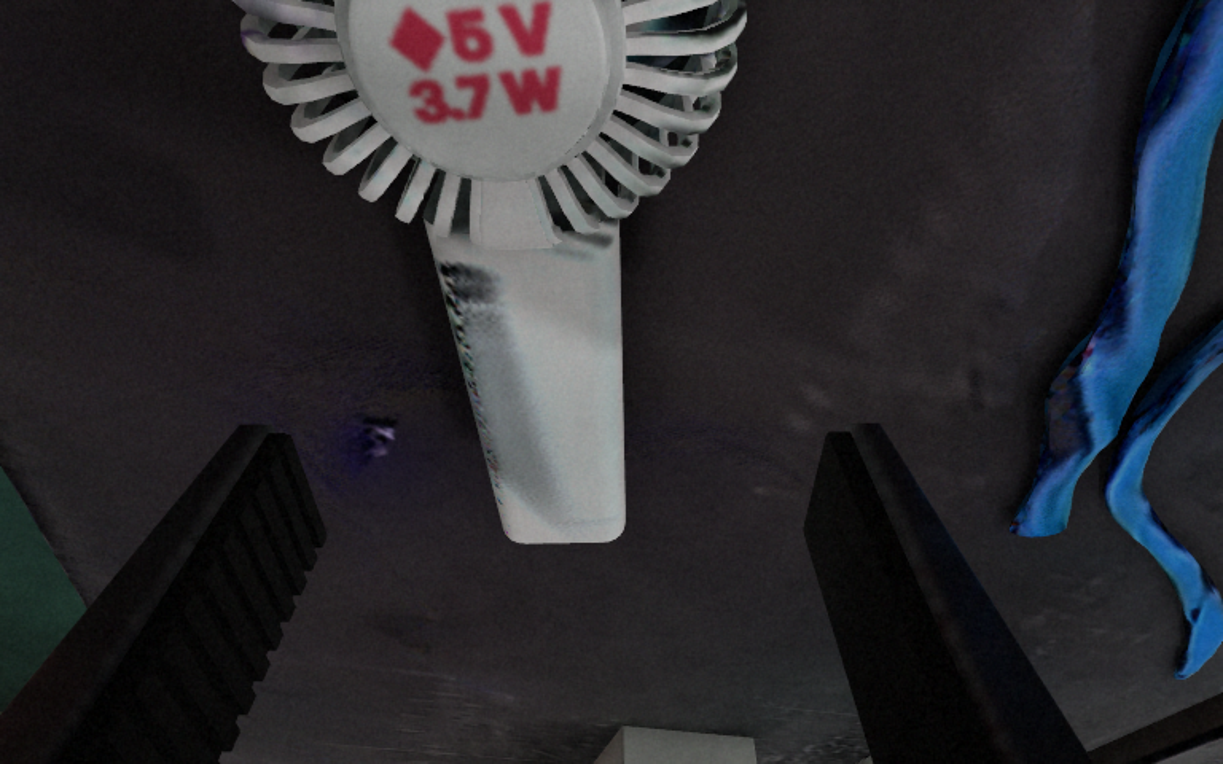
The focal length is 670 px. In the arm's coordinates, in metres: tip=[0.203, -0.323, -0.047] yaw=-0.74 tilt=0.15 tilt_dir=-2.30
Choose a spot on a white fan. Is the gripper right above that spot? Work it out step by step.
White fan: pixel (548, 362)
Where the gripper would land: (570, 376)
Gap right in the image: about -0.003 m
Gap up in the image: about 0.004 m
Image right, in the arm's axes = (cos(yaw), sin(yaw)) = (cos(-0.74), sin(-0.74)) = (0.738, -0.674)
Image up, in the arm's axes = (-sin(yaw), cos(yaw)) = (0.674, 0.738)
Move = gap right * image right + gap up * image up = -0.003 * (0.738, -0.674) + 0.004 * (0.674, 0.738) = (0.000, 0.005) m
Target = tip + move = (0.203, -0.323) + (0.000, 0.005) = (0.203, -0.318) m
Distance to move = sqrt(0.000^2 + 0.005^2) = 0.005 m
Lined up (within 0.02 m)? 0.005 < 0.02, so yes
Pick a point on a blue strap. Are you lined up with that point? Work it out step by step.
Blue strap: pixel (1161, 258)
Where the gripper would land: (570, 376)
Gap right in the image: about 0.112 m
Gap up in the image: about 0.006 m
Image right, in the arm's axes = (cos(yaw), sin(yaw)) = (cos(-0.74), sin(-0.74)) = (0.738, -0.674)
Image up, in the arm's axes = (-sin(yaw), cos(yaw)) = (0.674, 0.738)
Move = gap right * image right + gap up * image up = 0.112 * (0.738, -0.674) + 0.006 * (0.674, 0.738) = (0.087, -0.071) m
Target = tip + move = (0.203, -0.323) + (0.087, -0.071) = (0.290, -0.394) m
Distance to move = sqrt(0.087^2 + (-0.071)^2) = 0.112 m
Lined up (within 0.02 m)? 0.112 >= 0.02, so no
